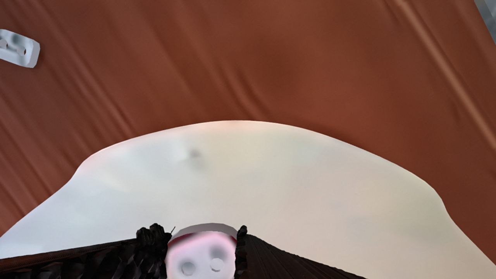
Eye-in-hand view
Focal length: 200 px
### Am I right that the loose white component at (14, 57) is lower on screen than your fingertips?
No.

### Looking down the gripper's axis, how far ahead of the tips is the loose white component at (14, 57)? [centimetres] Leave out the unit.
2.3

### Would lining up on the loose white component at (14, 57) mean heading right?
No.

